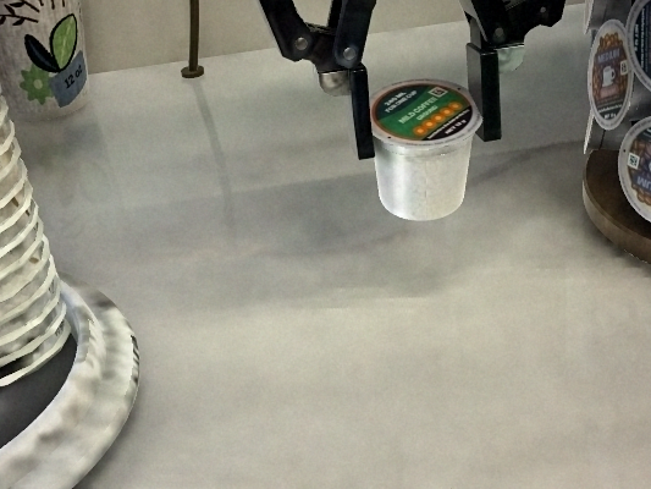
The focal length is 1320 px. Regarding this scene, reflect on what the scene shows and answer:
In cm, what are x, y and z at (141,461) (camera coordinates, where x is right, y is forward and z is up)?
(-7.4, 52.7, -8.7)

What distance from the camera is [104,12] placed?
0.893 meters

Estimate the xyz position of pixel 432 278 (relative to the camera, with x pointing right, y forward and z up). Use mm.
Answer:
(51, 627, -16)

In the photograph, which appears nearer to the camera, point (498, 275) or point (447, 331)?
point (447, 331)

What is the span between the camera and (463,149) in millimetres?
532

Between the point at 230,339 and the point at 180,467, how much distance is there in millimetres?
91

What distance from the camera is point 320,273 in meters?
0.642

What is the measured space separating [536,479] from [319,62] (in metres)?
0.179

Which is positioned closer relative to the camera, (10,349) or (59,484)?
(59,484)

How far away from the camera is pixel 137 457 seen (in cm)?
52.9

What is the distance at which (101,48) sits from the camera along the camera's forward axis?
904 mm

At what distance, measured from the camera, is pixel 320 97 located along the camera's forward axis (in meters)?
0.835

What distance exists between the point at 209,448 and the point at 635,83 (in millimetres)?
245

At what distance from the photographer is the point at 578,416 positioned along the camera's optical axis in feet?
1.718

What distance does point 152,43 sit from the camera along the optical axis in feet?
2.976

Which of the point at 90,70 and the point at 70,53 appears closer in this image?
the point at 70,53

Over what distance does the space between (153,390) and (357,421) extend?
0.094m
